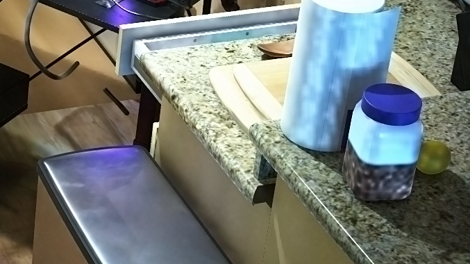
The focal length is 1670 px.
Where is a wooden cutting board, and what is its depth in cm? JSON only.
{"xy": [229, 101], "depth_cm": 325.6}
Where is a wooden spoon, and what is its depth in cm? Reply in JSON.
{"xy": [288, 48], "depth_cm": 348.0}
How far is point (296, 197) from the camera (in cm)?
296.2
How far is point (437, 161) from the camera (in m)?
2.890
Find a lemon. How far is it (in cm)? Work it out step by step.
Location: (430, 158)
Opposite edges: (431, 174), (438, 141)
Apparent size = √((438 - 431)² + (174 - 141)²) = 34 px
Physical size ≈ 5.9 cm
Distance from the camera = focal length · physical size / apparent size = 1670 · 5.9 / 34 = 289.8 cm
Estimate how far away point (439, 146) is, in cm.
289.9
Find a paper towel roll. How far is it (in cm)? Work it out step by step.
Location: (327, 80)
Opposite edges: (292, 56), (387, 72)
Apparent size = √((387 - 292)² + (72 - 56)²) = 96 px
Physical size ≈ 17.0 cm
Distance from the camera = focal length · physical size / apparent size = 1670 · 17.0 / 96 = 295.7 cm
